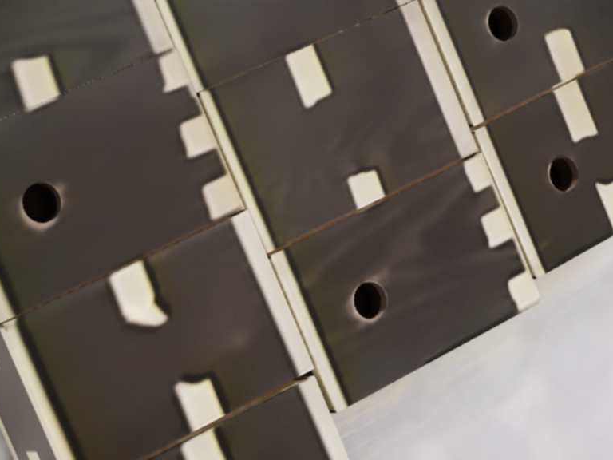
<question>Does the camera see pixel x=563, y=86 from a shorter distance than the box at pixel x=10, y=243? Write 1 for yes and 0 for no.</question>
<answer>0</answer>
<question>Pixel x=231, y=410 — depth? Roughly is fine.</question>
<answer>It's about 1.5m away.</answer>
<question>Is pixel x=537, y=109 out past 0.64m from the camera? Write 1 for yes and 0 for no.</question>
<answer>1</answer>
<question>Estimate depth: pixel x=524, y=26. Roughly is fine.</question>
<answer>Somewhere near 1.6m.</answer>
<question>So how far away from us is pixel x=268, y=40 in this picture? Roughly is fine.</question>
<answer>Approximately 1.5m.</answer>
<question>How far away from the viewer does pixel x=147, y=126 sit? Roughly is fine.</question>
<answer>About 1.4m.</answer>
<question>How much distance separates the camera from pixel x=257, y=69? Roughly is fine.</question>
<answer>It's about 1.5m away.</answer>
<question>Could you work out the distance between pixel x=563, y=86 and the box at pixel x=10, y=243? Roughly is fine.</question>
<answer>Straight line: 0.5m.</answer>
